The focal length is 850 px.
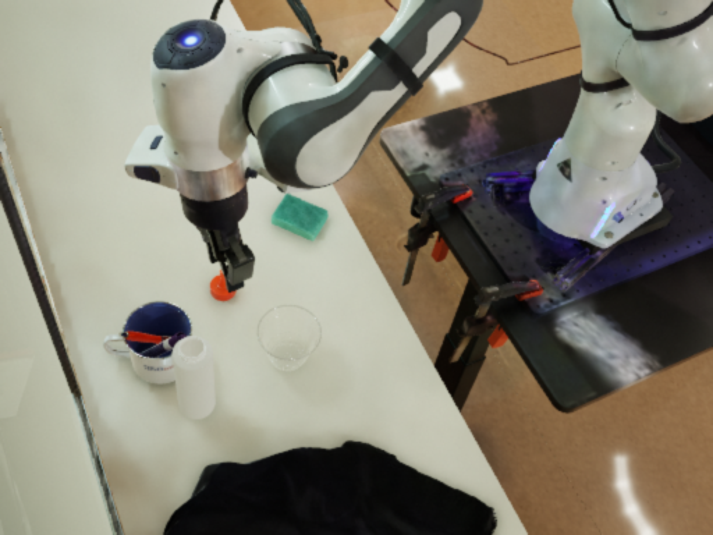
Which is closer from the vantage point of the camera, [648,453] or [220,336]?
[220,336]

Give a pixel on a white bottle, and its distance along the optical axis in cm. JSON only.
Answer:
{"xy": [191, 360], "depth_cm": 110.8}

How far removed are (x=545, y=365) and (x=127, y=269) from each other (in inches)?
26.49

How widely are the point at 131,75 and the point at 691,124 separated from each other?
41.97 inches

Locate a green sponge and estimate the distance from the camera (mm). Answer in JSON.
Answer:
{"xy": [287, 215], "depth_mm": 1449}

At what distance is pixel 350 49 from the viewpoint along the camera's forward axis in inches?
113.59

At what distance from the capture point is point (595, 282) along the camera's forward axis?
1.351 metres

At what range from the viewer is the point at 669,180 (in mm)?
1501

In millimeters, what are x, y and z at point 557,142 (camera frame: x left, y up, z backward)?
(-317, 196, -1343)

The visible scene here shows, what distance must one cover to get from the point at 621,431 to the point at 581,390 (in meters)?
1.019

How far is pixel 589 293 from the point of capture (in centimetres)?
133.6

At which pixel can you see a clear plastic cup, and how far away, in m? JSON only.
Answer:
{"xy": [283, 335], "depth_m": 1.319}

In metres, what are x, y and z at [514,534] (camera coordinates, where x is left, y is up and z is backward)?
(-0.221, -0.373, -1.192)

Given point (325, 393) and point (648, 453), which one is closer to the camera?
point (325, 393)

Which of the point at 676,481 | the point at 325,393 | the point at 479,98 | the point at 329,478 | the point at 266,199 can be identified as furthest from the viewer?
the point at 479,98

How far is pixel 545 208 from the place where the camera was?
1.343 m

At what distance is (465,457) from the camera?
4.101ft

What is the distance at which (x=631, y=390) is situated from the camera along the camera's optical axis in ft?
7.366

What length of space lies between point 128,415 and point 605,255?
78.0 cm

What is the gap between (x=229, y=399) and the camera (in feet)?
4.140
